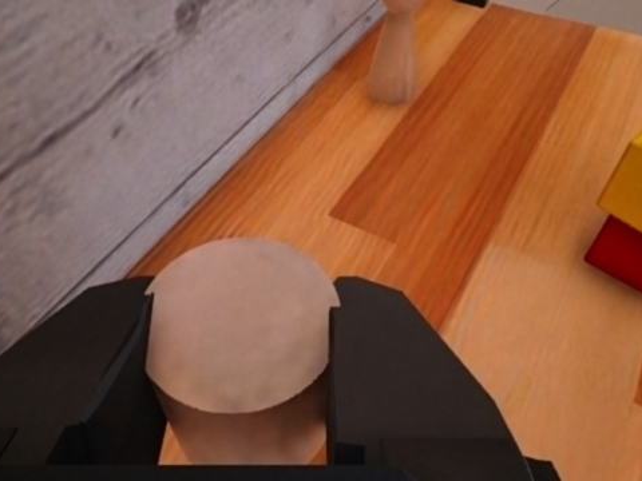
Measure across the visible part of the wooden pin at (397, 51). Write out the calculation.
Actual size: about 1.8 cm
Edges: (376, 49), (415, 53)
Size in the image = sqrt((415 - 376)^2 + (53 - 49)^2) = 39 px
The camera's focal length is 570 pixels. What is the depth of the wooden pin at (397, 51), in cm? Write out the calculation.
Depth = focal length * actual size / size in the image = 570 * 1.8 / 39 = 26.3 cm
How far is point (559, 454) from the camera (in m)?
0.166
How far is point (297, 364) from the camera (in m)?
0.074
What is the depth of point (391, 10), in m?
0.243
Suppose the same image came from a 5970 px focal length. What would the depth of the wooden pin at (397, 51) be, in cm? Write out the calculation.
Depth = focal length * actual size / size in the image = 5970 * 1.8 / 39 = 275.5 cm
